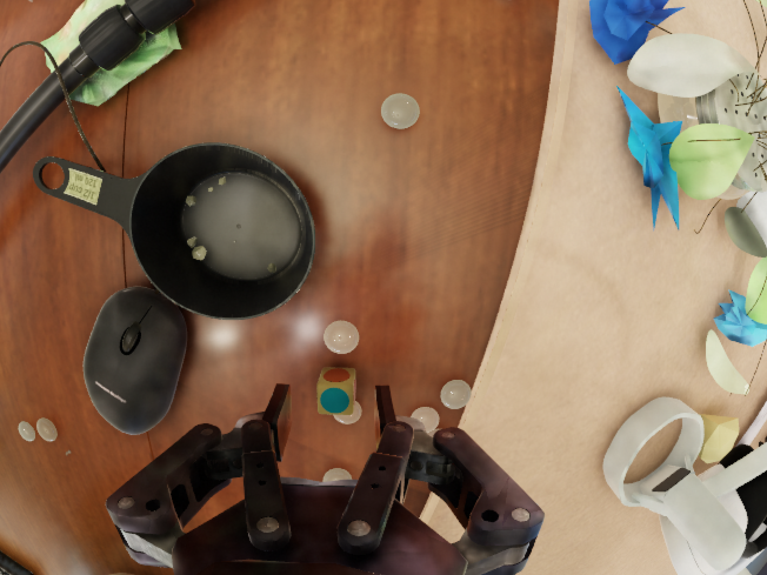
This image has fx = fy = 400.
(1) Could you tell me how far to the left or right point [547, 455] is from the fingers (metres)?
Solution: right 0.150 metres
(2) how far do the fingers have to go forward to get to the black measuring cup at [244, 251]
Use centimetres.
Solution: 3.3 centimetres
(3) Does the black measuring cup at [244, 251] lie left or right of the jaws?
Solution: left
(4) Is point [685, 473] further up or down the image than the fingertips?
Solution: down
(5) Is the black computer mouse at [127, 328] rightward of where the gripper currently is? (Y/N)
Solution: N
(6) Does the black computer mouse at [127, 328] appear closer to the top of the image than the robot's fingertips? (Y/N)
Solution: Y
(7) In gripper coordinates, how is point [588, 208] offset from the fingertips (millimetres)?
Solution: right 149 millimetres; up 99 millimetres; forward 34 millimetres
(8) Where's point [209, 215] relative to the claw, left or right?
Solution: left
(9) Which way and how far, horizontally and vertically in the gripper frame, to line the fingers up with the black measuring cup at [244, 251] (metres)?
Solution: left 0.050 metres; up 0.070 metres
